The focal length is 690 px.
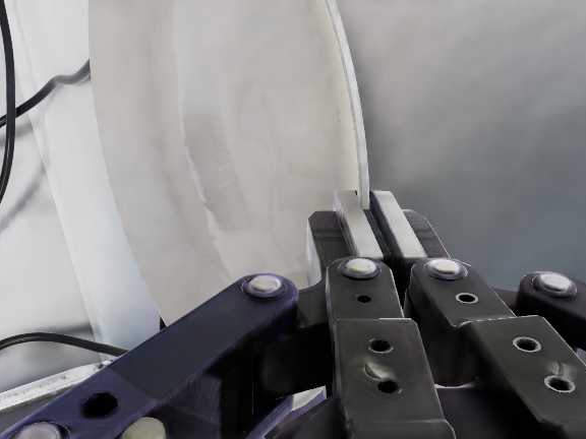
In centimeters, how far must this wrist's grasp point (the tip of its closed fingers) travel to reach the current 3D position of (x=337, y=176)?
2.4

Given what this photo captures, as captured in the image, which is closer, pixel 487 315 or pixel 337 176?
pixel 487 315

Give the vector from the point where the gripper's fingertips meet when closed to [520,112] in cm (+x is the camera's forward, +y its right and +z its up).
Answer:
(0.6, 4.2, 2.9)

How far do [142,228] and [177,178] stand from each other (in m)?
0.032

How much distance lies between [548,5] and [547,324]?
93 mm

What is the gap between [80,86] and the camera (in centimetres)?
48.3

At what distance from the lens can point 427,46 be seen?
19.9cm

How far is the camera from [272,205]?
0.726 feet

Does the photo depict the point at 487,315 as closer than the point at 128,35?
Yes

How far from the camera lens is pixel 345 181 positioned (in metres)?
0.187

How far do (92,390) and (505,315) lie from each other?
6.6 cm

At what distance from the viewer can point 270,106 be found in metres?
0.209

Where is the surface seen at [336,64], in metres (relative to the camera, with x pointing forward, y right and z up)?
(0.172, 0.011, 0.039)

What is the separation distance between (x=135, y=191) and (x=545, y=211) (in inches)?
7.24

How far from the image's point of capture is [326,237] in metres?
0.150

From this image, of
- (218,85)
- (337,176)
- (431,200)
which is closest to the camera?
(337,176)

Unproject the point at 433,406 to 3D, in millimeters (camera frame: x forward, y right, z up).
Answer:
(84, 17, -23)

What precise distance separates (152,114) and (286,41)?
0.112 m

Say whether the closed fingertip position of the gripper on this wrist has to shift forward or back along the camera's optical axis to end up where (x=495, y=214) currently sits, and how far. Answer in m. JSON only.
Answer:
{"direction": "forward", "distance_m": 0.021}

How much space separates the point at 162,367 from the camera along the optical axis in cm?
9.8

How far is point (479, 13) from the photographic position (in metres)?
0.182

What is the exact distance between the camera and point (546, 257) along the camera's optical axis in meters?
0.182

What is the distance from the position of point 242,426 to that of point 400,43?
0.444 ft

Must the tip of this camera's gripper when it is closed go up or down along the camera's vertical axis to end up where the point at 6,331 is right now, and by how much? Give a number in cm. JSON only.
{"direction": "down", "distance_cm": 9.3}

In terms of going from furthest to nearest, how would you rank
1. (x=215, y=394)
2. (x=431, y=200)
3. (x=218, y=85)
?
(x=218, y=85), (x=431, y=200), (x=215, y=394)

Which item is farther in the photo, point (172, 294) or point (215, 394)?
point (172, 294)

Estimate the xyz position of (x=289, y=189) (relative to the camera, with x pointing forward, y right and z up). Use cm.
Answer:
(21.1, -0.1, 0.9)
